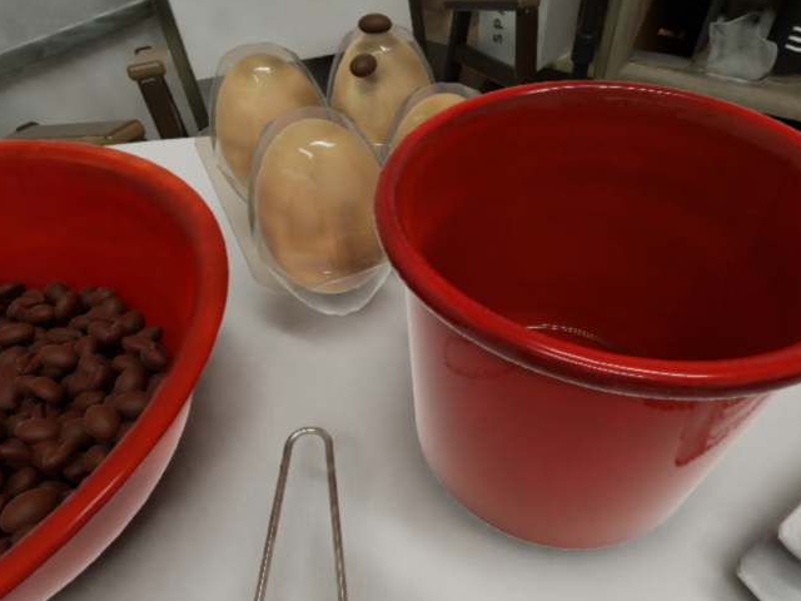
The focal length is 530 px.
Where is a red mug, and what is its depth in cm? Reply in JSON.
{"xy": [537, 374], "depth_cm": 8.3}
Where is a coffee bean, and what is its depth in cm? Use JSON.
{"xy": [43, 502], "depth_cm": 11.5}
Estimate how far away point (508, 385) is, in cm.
8.8
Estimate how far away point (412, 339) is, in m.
0.12
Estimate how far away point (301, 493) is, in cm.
14.5
